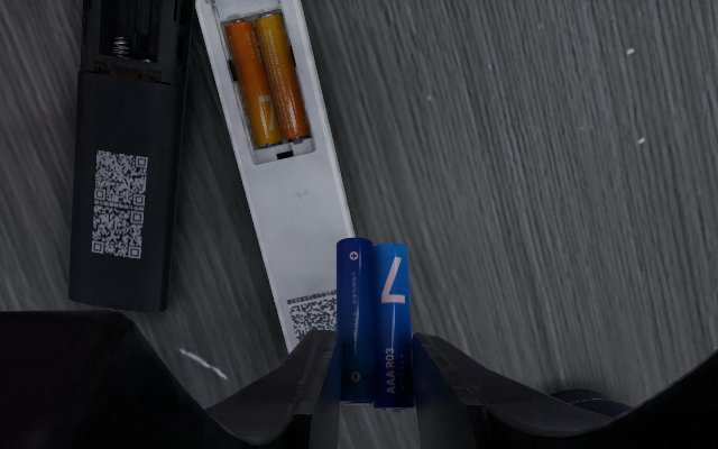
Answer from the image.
With respect to the gripper tips, the lateral displacement of the blue battery at pixel (360, 277) is four millimetres left.
To bring the tool in line with the black remote control at pixel (108, 234), nudge it left.
Relative to the end effector, point (695, 83) falls on the right.
The fingertips would draw level with point (595, 211) after a forward move of eighty-six millimetres.
Along the gripper's pointing direction, point (695, 83) lies ahead of the fingertips by one hundred eleven millimetres.
